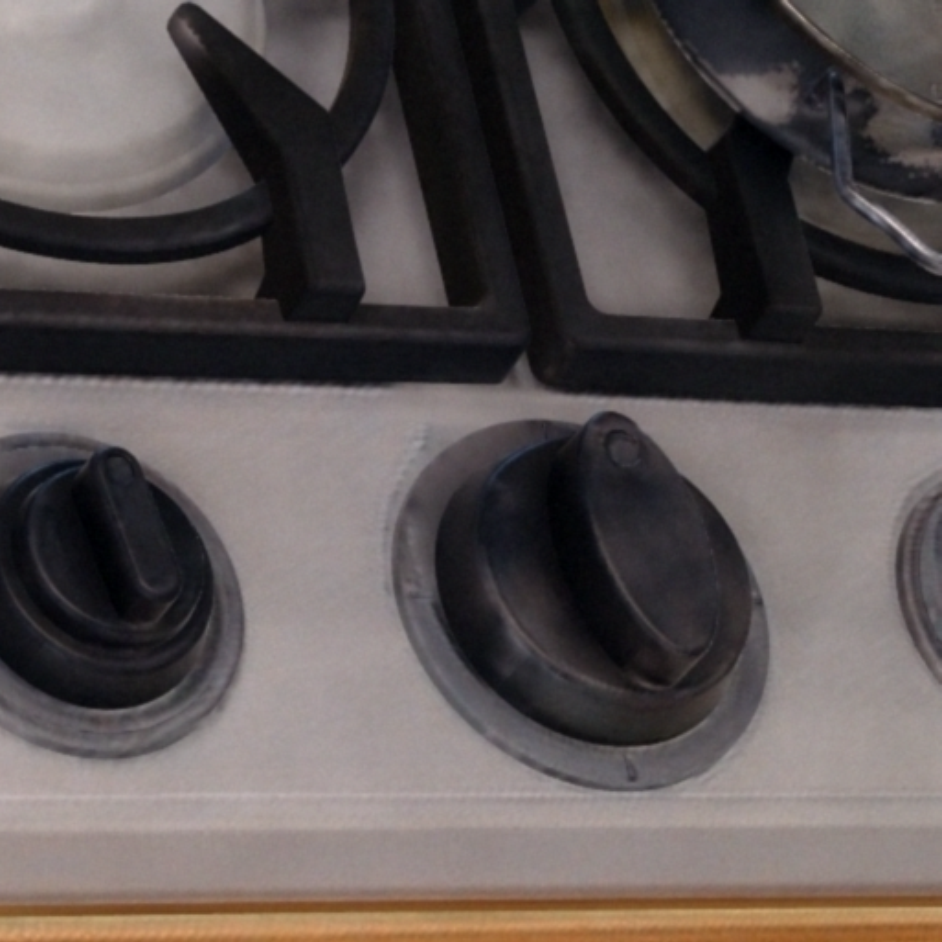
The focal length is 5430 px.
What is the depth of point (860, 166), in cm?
79.7
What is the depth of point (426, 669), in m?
0.76
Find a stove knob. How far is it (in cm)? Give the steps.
Position in the image: (129, 617)
Endpoints: (31, 468), (148, 702)
Size in the image = sqrt((148 - 31)^2 + (702 - 468)^2) = 262 px
Physical size ≈ 3.5 cm
Depth = focal length * physical size / size in the image = 5430 * 3.5 / 262 = 72.5 cm
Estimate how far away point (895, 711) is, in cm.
78.7
